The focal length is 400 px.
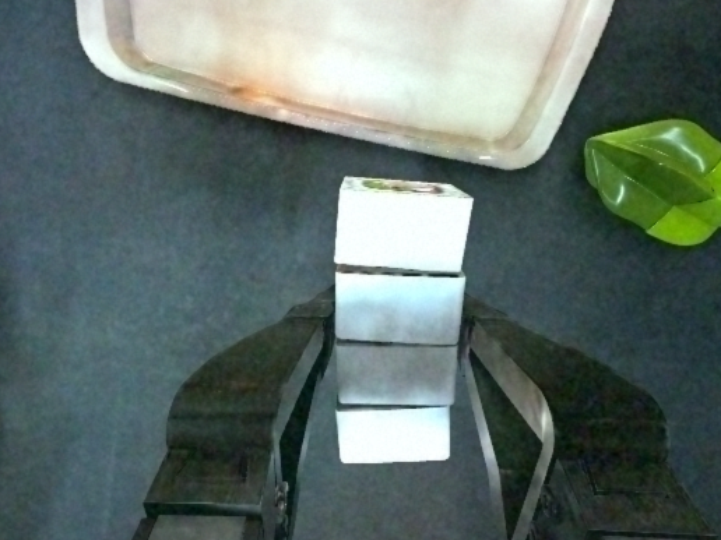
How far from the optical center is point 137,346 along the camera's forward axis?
0.234 meters

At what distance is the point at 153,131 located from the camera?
191 mm

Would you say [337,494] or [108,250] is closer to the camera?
[108,250]

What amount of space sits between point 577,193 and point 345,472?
0.220m

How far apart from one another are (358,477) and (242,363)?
21.4cm

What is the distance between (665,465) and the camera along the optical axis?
0.071 metres

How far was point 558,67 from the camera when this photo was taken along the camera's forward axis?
6.75 inches

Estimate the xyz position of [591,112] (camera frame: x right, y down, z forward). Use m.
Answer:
(0.112, -0.077, 0.187)

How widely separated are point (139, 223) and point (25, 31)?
0.321 ft

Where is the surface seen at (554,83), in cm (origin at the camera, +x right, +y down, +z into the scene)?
(8.7, -8.5, 17.3)

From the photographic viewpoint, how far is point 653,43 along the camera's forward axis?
0.176m

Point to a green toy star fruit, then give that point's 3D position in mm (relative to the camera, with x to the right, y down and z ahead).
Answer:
(675, 228), at (145, -20, 180)

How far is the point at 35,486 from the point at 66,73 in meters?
0.263

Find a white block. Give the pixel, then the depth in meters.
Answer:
[393,362], 0.122 meters

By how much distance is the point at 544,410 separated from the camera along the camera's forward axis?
0.076m

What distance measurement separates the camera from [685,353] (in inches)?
9.21

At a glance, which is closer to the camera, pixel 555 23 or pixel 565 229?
pixel 555 23

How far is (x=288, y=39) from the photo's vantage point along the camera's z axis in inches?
6.85

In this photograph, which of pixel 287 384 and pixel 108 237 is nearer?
pixel 287 384
